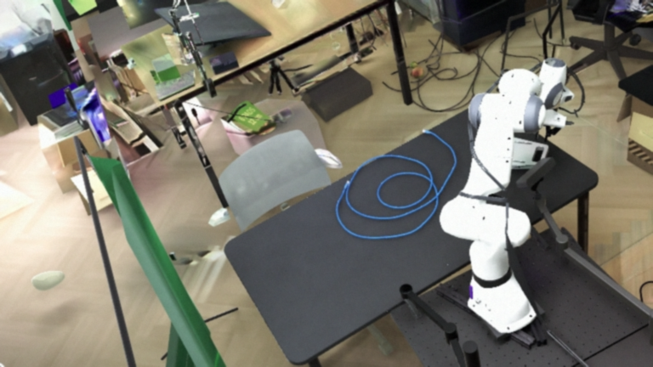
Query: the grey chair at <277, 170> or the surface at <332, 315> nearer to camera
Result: the surface at <332, 315>
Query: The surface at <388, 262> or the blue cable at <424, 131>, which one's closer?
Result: the surface at <388, 262>
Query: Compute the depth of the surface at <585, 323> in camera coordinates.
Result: roughly 7 feet
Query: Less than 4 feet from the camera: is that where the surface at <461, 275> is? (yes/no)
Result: no
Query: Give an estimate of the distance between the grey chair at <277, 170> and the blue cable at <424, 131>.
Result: roughly 2 feet
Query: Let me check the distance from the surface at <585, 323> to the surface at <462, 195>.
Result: roughly 2 feet
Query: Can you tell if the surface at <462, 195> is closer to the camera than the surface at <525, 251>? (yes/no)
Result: yes
